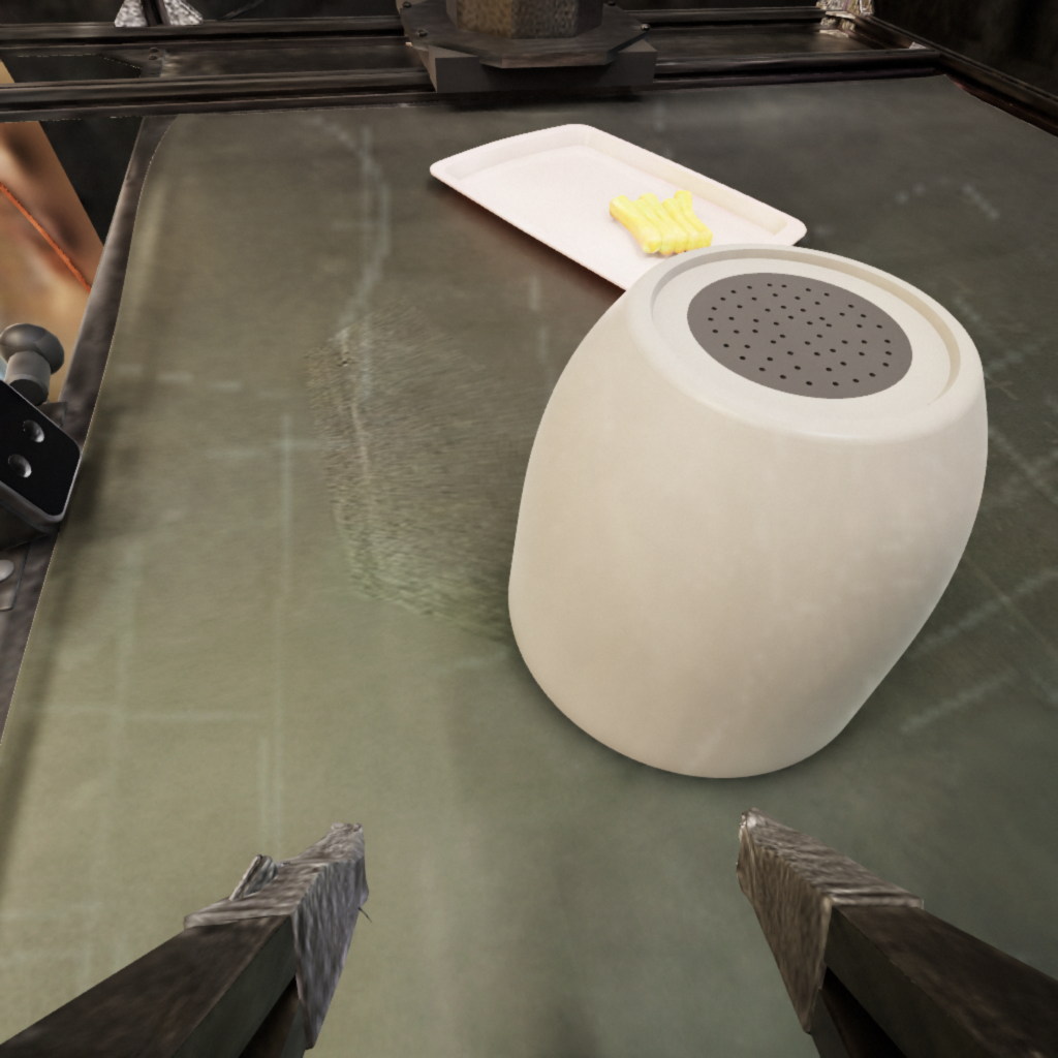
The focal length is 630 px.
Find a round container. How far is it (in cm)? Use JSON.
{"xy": [704, 411], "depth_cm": 12.1}
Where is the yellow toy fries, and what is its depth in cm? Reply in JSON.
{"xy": [672, 215], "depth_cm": 38.6}
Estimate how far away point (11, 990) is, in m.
0.147
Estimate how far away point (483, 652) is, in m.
0.208
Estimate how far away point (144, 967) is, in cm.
7.2
